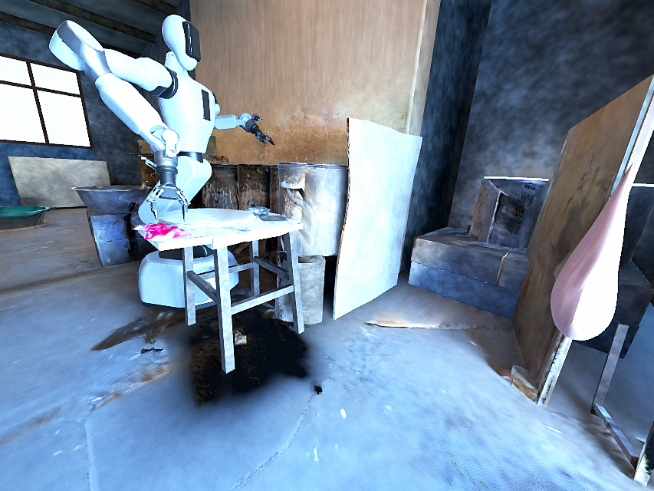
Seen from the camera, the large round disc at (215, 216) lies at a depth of 1.03 meters.
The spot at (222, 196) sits 2.35 meters from the camera.
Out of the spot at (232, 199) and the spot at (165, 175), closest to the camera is the spot at (165, 175).
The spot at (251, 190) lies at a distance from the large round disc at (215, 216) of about 1.26 meters.
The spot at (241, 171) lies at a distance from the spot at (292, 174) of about 1.21 meters.
